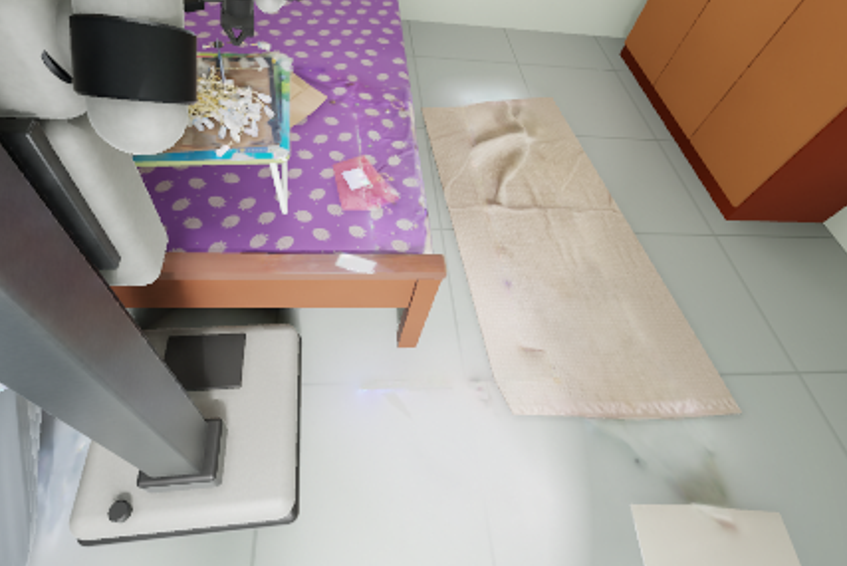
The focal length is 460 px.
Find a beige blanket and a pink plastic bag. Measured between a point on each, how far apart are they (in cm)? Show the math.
Beige blanket: at (607, 340), depth ≈ 158.6 cm
Pink plastic bag: at (377, 187), depth ≈ 128.2 cm
Difference in the image plane ≈ 92.9 cm
Depth difference = 158.6 - 128.2 = 30.4 cm
Total distance = √(difference in the image plane² + depth difference²) = √(92.9² + 30.4²) = 97.7 cm
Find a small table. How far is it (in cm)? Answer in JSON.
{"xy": [282, 82], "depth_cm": 109.7}
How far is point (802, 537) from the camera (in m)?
1.290
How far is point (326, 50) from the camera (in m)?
1.664
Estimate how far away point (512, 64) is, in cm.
260.9
